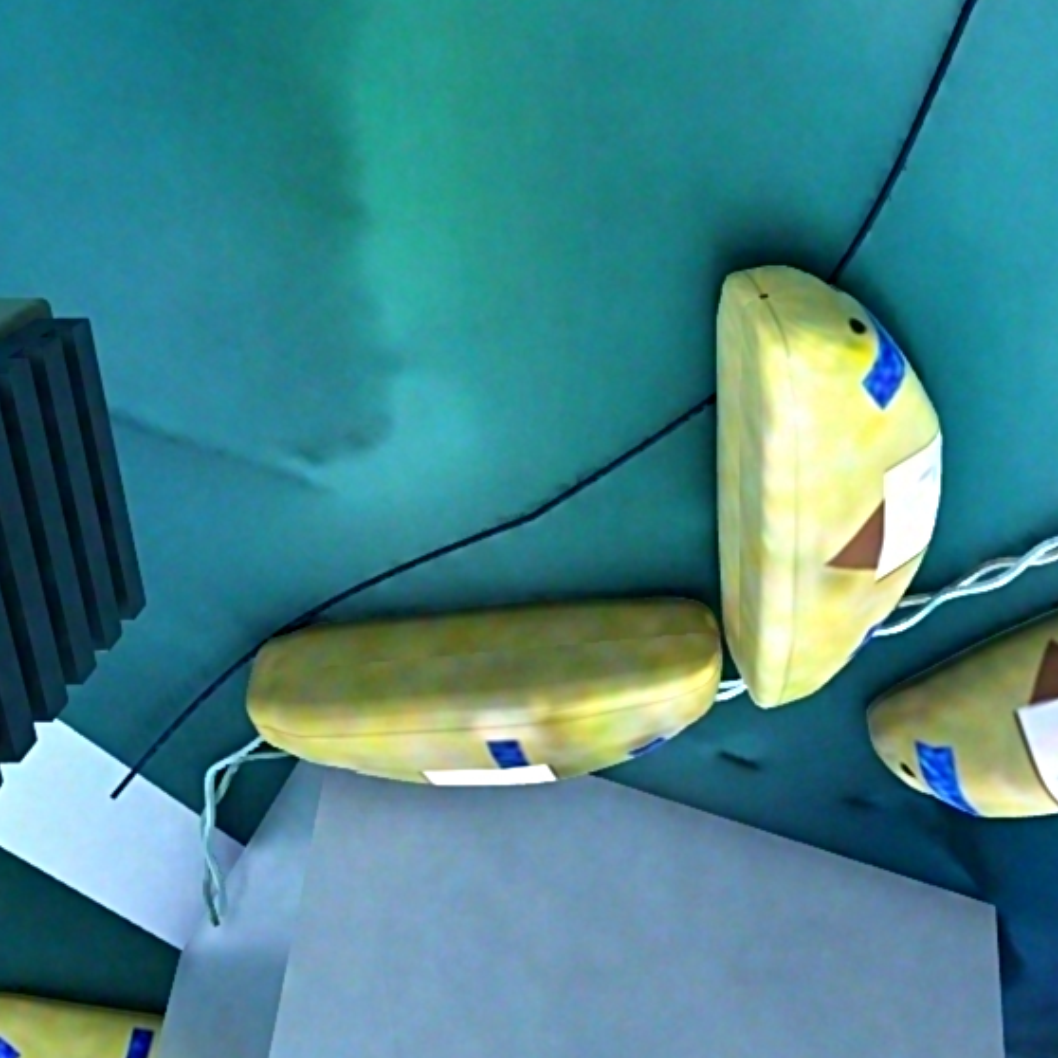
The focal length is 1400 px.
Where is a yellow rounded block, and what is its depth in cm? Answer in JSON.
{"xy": [416, 674], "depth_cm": 27.0}
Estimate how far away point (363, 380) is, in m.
0.238
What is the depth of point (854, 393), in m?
0.210
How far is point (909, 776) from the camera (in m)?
0.299
